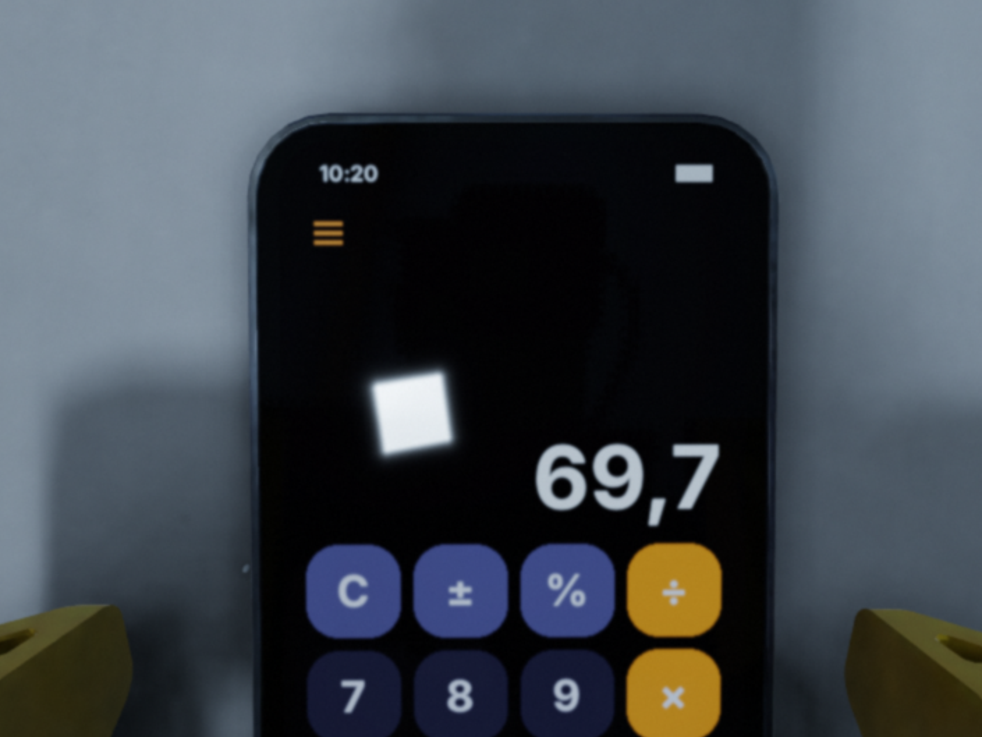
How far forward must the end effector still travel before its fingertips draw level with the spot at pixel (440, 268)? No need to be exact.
1 inch.
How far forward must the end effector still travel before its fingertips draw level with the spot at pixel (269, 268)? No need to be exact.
1 inch.
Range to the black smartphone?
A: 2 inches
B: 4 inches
B
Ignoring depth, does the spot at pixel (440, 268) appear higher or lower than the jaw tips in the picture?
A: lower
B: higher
B
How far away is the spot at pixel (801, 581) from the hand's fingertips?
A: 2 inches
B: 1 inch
A
